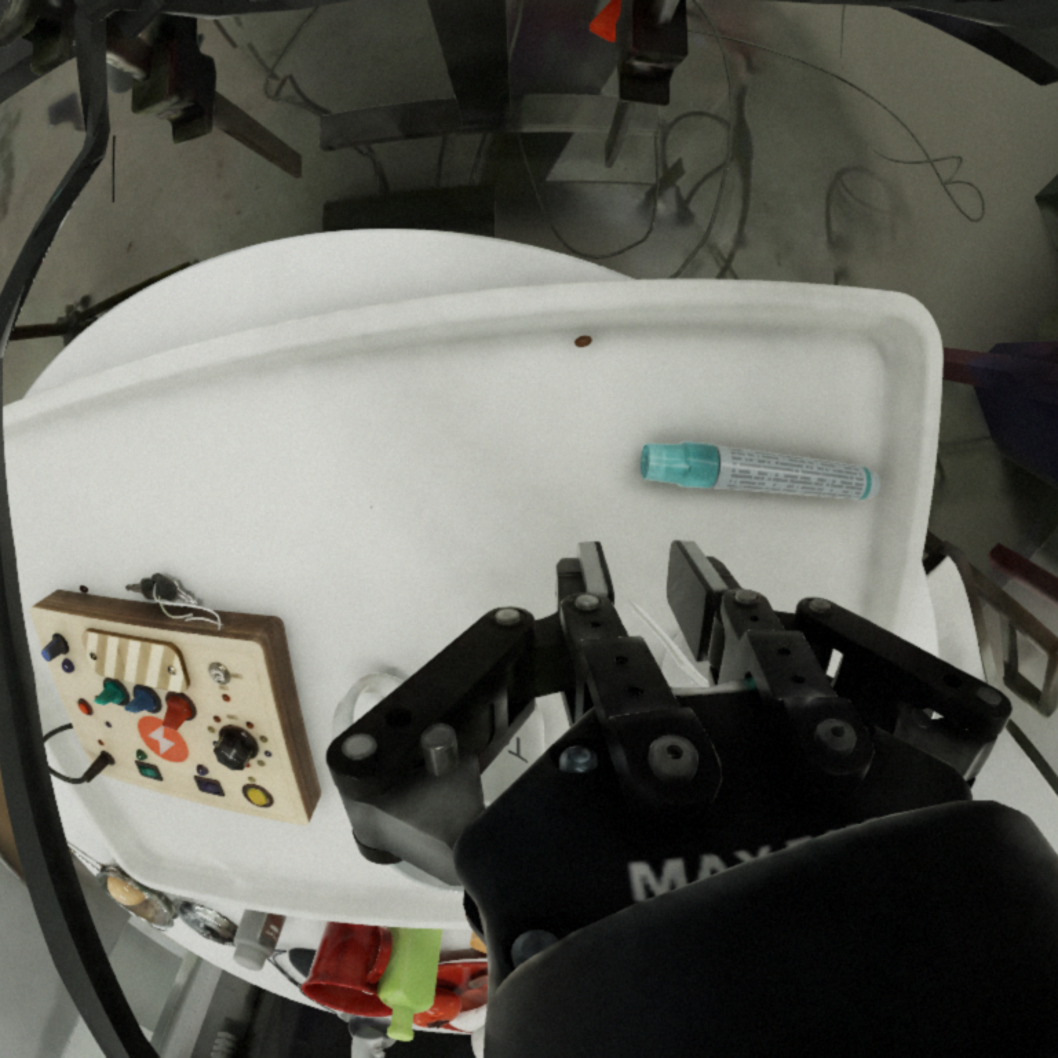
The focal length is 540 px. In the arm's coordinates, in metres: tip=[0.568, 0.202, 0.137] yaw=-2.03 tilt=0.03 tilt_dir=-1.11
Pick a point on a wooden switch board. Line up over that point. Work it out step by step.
Wooden switch board: pixel (159, 726)
Going straight down, the gripper lands at: (594, 485)
Offset right in the image: about -0.273 m
Offset up in the image: about -0.144 m
Image right, in the arm's axes = (cos(yaw), sin(yaw)) = (cos(-2.03), sin(-2.03)) = (-0.443, -0.896)
Image up, in the arm's axes = (-sin(yaw), cos(yaw)) = (0.896, -0.443)
Move = offset right * image right + offset up * image up = -0.273 * (-0.443, -0.896) + (-0.144) * (0.896, -0.443) = (-0.008, 0.308) m
Target = tip + move = (0.568, 0.202) + (-0.008, 0.308) = (0.560, 0.510) m
Distance to move = sqrt((-0.008)^2 + 0.308^2) = 0.308 m
Already lined up (within 0.02 m)? 0.308 >= 0.02, so no
